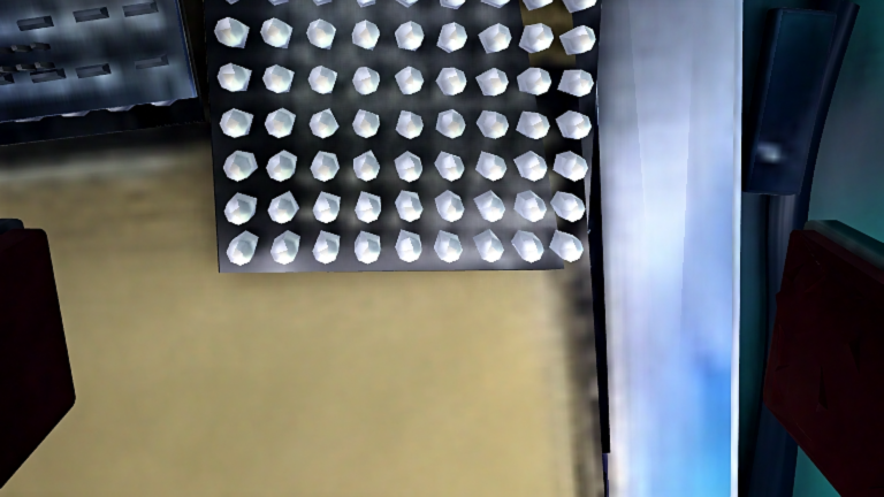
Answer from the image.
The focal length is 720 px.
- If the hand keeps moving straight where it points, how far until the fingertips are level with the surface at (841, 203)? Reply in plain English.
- I'd say 8.9 cm.
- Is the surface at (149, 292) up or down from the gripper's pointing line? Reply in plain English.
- In gripper coordinates, the vertical direction toward the surface at (149, 292) is down.
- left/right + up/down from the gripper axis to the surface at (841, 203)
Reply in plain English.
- In the gripper frame, pointing the fingers straight at the surface at (841, 203) calls for a shift of 9.8 cm right and 1.2 cm down.
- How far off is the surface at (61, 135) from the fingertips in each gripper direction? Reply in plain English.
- The fingertips need to go 6.1 cm left, 1.2 cm up and 4.9 cm forward.
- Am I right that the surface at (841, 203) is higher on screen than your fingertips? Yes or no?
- Yes.
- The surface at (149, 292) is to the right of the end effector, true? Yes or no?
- no
